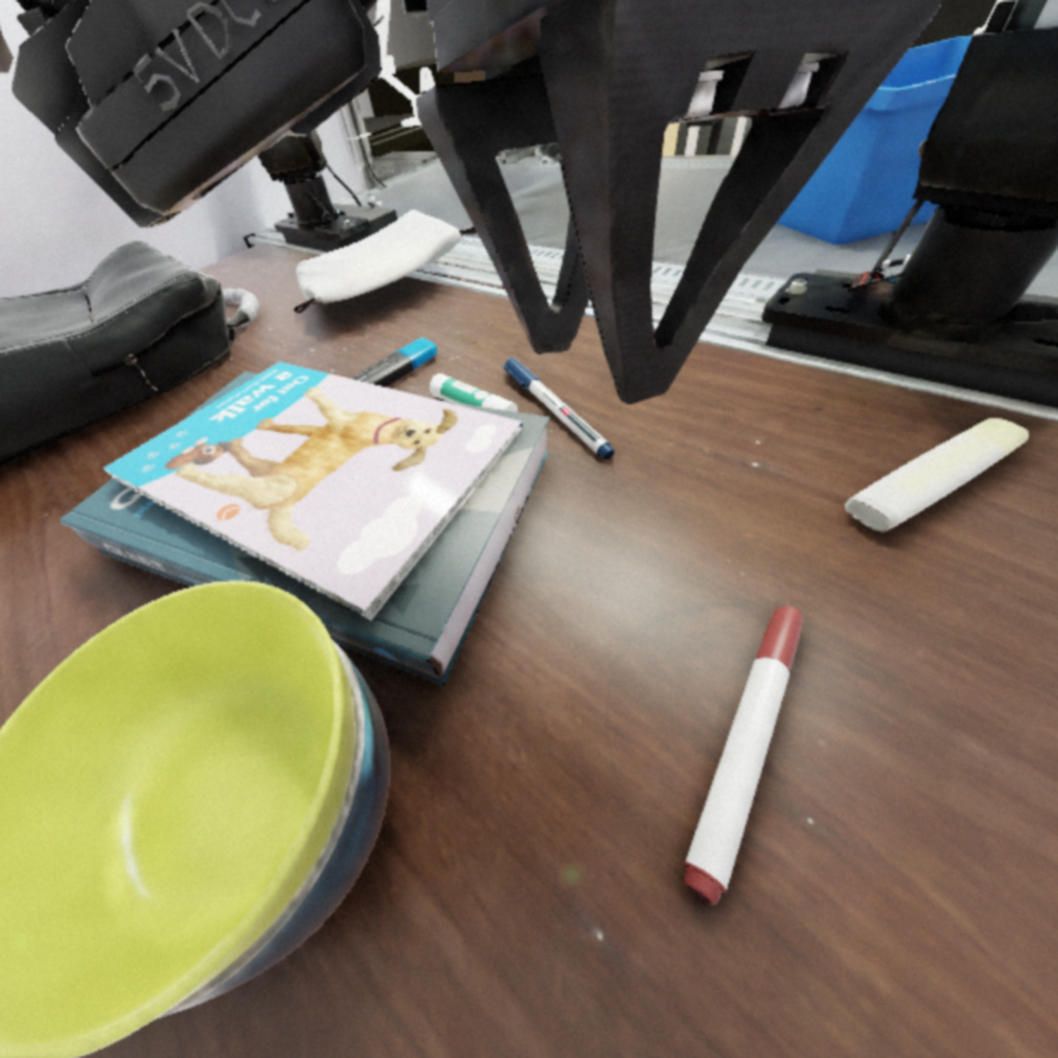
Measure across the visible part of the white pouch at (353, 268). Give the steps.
Real span ≈ 18.6 cm
Edge pixels: (303, 292), (448, 224)
Span in the image = √((448 - 303)² + (292 - 224)²) = 160 px
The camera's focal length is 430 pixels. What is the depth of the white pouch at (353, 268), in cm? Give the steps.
Depth = focal length · real span / span in the image = 430 · 18.6 / 160 = 50.0 cm
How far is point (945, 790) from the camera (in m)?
0.158
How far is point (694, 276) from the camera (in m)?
0.106
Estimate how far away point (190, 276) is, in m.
0.422
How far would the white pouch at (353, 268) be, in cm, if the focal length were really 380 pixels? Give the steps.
Depth = focal length · real span / span in the image = 380 · 18.6 / 160 = 44.2 cm
